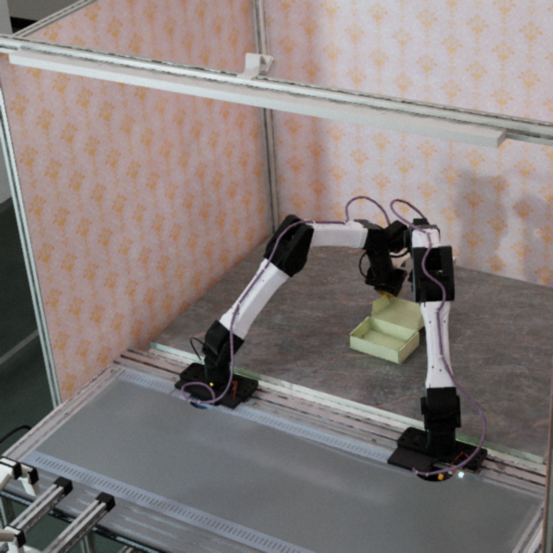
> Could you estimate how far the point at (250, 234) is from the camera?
3.73 m
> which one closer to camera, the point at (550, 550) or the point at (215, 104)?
The point at (550, 550)
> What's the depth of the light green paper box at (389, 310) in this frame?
3.31 m
